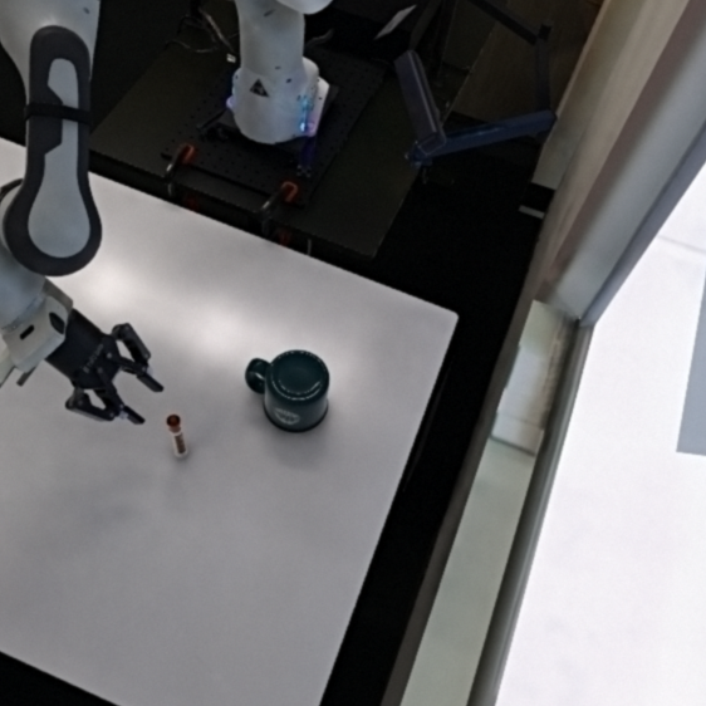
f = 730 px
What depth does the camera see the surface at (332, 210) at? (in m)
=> Approx. 1.4 metres
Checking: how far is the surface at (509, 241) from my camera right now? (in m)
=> Approx. 2.5 metres
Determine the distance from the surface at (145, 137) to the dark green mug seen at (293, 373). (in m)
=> Approx. 0.6 metres
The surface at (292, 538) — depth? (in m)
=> Approx. 1.1 metres
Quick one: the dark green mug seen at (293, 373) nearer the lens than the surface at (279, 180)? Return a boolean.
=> True
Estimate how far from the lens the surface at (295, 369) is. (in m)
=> Approx. 1.1 metres
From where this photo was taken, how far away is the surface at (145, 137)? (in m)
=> Approx. 1.4 metres
